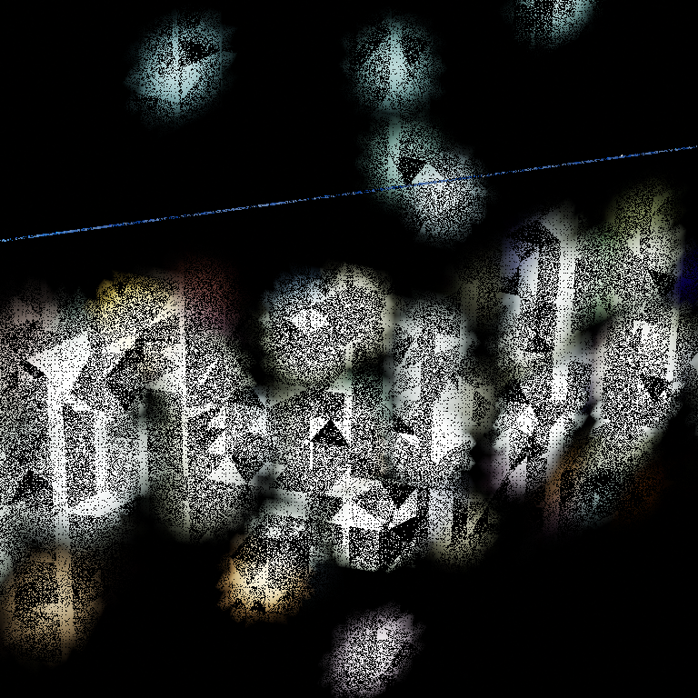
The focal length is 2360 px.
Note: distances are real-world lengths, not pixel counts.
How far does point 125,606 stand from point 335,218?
939 mm

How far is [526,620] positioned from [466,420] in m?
0.480

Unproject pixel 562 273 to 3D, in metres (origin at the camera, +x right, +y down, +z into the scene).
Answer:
(0.367, -0.131, 4.073)

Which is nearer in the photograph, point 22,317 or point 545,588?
point 22,317

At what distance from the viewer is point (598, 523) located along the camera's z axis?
436.5 centimetres

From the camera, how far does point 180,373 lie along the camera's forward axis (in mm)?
3913

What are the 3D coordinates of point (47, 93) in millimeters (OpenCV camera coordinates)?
(-459, -390, 3600)

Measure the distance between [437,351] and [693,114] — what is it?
1.941 ft

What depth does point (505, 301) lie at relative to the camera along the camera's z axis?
406.2 centimetres

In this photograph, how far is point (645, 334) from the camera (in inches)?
165.16

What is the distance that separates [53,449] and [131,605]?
30.44 inches

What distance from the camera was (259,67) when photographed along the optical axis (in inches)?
145.62

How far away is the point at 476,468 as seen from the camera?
4.210 metres

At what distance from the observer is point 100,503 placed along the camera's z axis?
3.981m

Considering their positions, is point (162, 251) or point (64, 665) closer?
point (162, 251)

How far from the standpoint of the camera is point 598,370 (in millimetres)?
4198

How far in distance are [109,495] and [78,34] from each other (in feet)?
2.719

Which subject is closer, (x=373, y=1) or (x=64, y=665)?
(x=373, y=1)

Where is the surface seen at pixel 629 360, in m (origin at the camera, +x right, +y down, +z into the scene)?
(0.500, 0.020, 4.210)

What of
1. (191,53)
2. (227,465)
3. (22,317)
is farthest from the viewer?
(227,465)

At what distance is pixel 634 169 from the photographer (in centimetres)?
402.3

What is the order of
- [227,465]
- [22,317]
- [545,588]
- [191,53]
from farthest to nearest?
[545,588], [227,465], [22,317], [191,53]

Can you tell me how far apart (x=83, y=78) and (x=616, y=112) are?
92.3 centimetres
